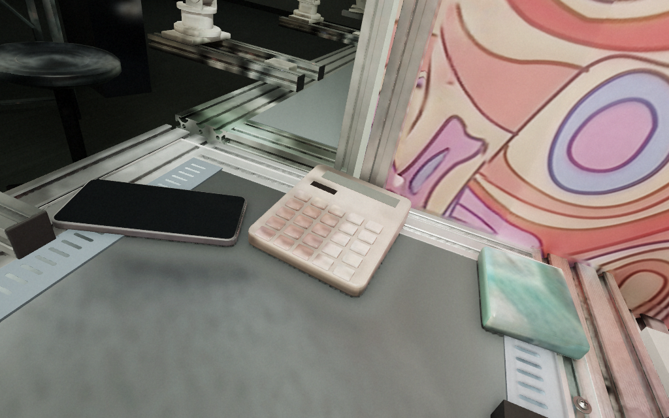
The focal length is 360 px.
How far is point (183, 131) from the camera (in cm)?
50.1
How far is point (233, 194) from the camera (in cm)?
40.2
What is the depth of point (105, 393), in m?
0.214
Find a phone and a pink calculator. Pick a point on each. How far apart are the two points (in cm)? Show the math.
Phone: pixel (125, 217), depth ~ 32.7 cm
Pink calculator: pixel (348, 216), depth ~ 35.8 cm
Difference across the image ~ 20.4 cm
Depth difference = 35.8 - 32.7 = 3.1 cm
Distance = sqrt(difference across the image**2 + depth difference**2) = sqrt(20.4**2 + 3.1**2) = 20.6 cm
